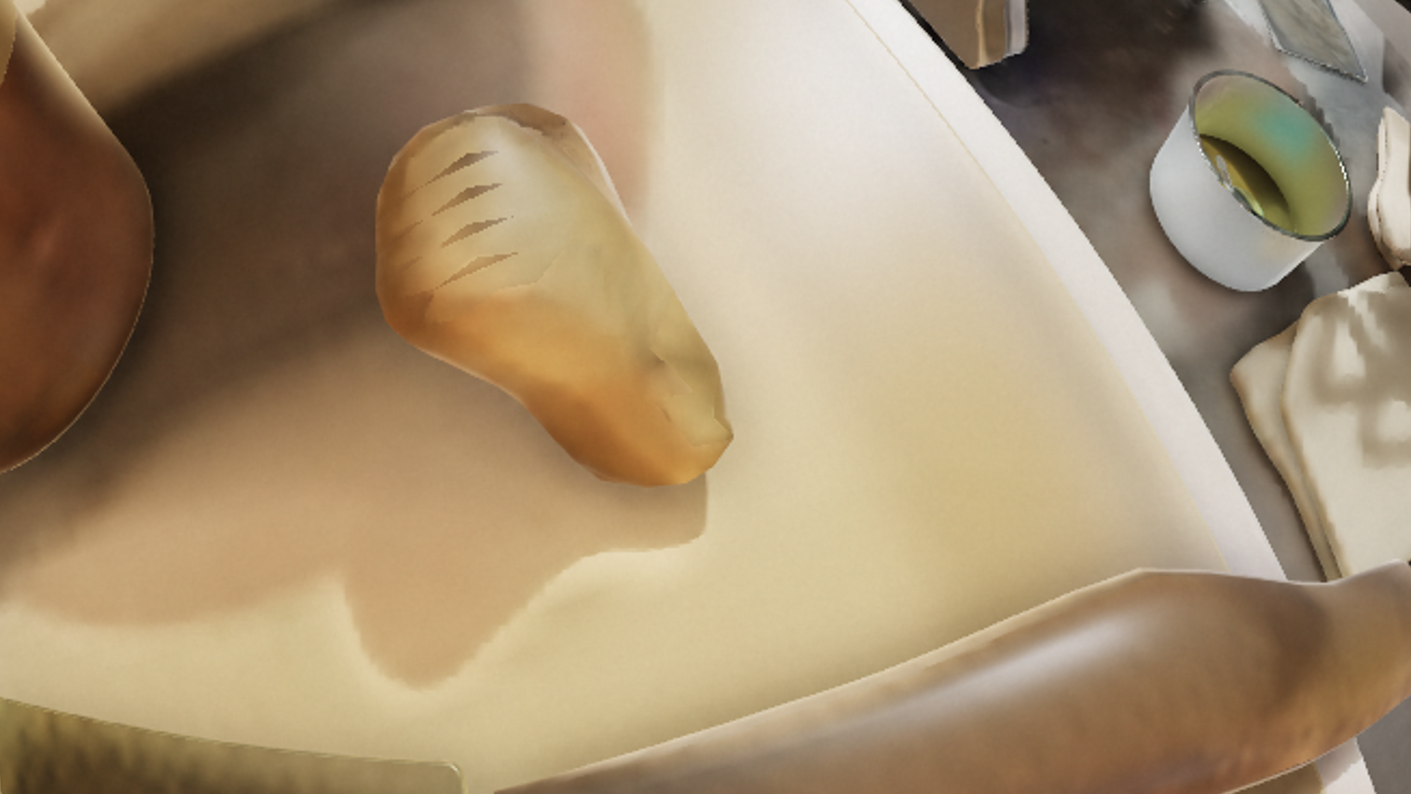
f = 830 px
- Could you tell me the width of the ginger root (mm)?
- around 26 mm
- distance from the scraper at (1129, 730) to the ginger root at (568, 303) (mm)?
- around 78 mm
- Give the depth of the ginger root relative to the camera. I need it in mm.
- around 84 mm
